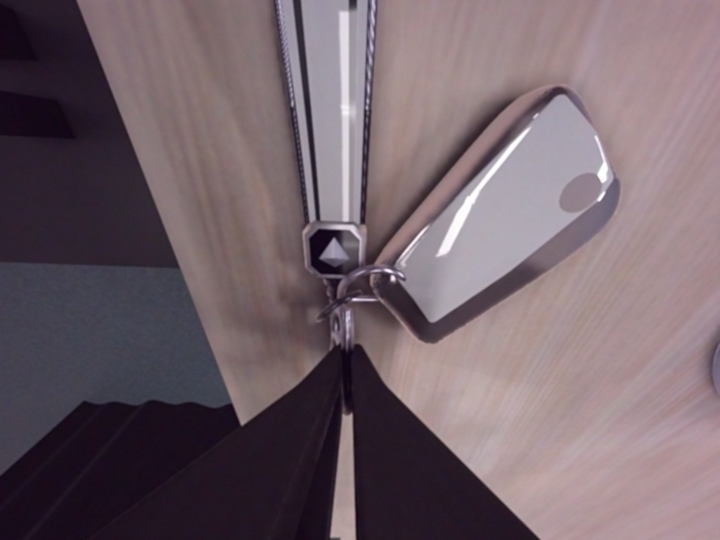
The surface at (x=396, y=239) and the surface at (x=425, y=478): which one is nearer to the camera?
Between the surface at (x=396, y=239) and the surface at (x=425, y=478), the one closer to the camera is the surface at (x=425, y=478).
What's the camera's distance to the key fob keychain at (x=486, y=230) in cm?
The distance from the camera to the key fob keychain at (x=486, y=230) comes out to 5.5 centimetres.
Could you check if the surface at (x=489, y=271) is closer to the camera than 3 centimetres? Return a boolean.
False
